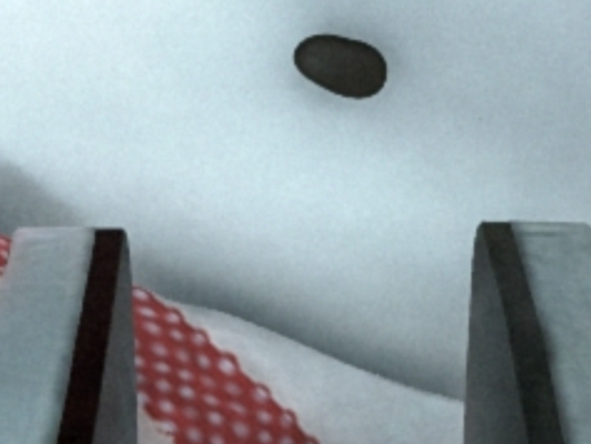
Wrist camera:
Quick one: depth of the point at x=559, y=392? In cm, please. -> Looking through the camera, the point at x=559, y=392 is about 10.1 cm away.
What's the depth to the point at x=258, y=290? In cm, please. -> The point at x=258, y=290 appears at a camera distance of 20.0 cm.
the depth at the coffee bean at x=355, y=66? In cm, please. -> The range from the camera to the coffee bean at x=355, y=66 is 18.7 cm.
